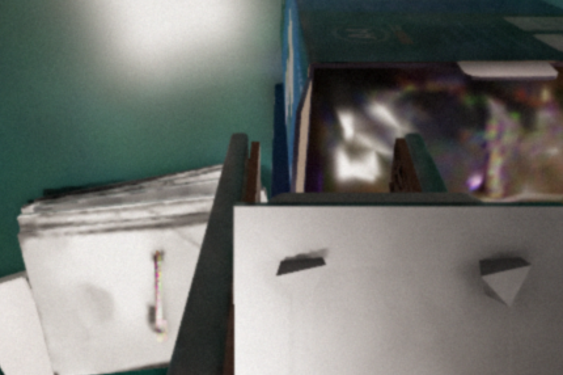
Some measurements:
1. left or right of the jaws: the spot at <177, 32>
Left for the spot at <177, 32>.
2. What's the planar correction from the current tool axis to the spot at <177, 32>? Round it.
Shift 10 cm left and 11 cm down.
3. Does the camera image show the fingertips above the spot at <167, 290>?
Yes.
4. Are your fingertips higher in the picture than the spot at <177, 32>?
No.
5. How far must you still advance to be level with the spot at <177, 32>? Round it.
41 cm along the approach axis.
